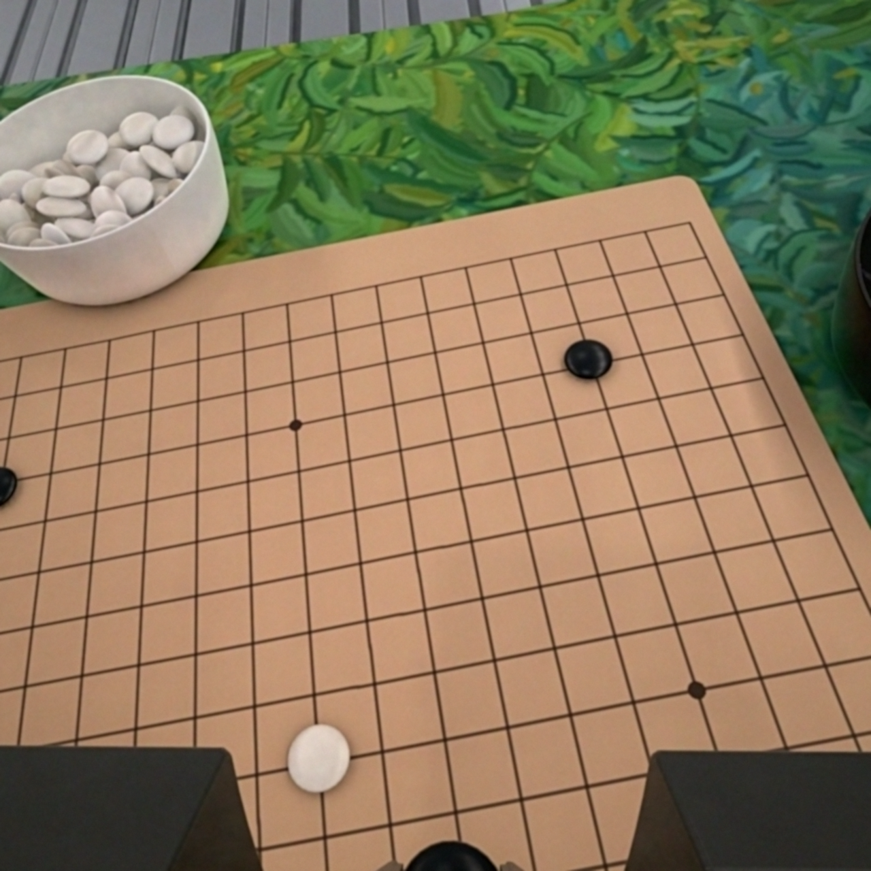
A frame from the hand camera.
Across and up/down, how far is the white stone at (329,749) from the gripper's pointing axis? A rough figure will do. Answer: left: 4 centimeters, down: 6 centimeters
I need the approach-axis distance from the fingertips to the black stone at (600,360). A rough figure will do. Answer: approx. 21 centimeters
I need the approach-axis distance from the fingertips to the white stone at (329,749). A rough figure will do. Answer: approx. 10 centimeters
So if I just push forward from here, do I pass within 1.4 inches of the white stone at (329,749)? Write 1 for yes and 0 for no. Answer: 0
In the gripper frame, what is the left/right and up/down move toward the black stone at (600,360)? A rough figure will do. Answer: right: 6 centimeters, up: 5 centimeters
